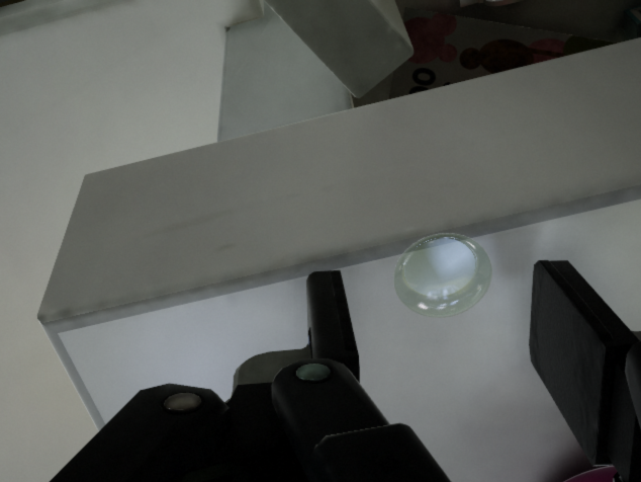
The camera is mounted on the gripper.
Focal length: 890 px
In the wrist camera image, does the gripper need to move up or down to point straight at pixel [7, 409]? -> down
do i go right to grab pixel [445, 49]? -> yes
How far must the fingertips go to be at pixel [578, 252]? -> 3.2 centimeters
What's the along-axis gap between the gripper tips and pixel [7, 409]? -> 27.1 centimeters
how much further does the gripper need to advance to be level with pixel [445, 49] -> 40.3 centimeters
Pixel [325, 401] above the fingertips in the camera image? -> no
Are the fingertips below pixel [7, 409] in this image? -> no
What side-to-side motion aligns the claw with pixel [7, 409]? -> left by 17.4 centimeters
